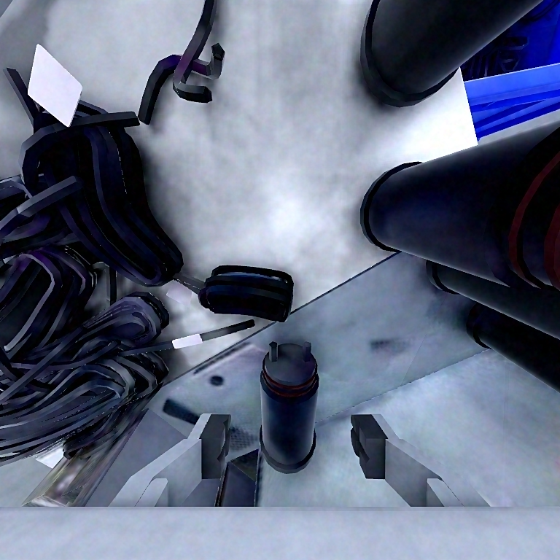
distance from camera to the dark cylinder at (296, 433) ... 12.0 cm
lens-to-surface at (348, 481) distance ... 13.1 cm
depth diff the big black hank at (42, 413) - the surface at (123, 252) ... 2.1 cm
